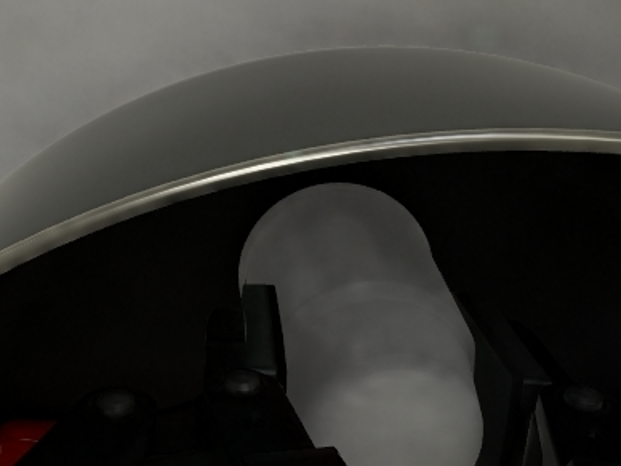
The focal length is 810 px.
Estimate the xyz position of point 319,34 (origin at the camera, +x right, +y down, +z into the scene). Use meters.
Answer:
(0.002, -0.045, 0.182)

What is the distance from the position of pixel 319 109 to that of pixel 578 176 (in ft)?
0.378

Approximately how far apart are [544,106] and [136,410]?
0.221 feet

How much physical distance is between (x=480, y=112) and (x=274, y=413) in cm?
5.2

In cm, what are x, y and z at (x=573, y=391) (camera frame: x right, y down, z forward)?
(3.9, 2.3, 12.8)

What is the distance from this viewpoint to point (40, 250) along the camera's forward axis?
0.083m

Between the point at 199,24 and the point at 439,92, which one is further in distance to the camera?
the point at 199,24

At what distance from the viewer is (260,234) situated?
0.613 feet

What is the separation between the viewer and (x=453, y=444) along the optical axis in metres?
0.135

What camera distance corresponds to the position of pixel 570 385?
0.133 m

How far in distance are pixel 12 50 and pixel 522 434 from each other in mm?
131

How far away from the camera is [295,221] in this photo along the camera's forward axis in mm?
178

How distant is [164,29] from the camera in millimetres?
178

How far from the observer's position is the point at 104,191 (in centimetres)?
8.8

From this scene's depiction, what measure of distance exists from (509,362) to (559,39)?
0.085 metres

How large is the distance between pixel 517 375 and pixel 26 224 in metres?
0.084

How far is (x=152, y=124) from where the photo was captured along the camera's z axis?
11.5 centimetres

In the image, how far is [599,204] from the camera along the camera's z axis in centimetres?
20.1

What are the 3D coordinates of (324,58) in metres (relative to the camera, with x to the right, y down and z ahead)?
(0.002, -0.029, 0.136)
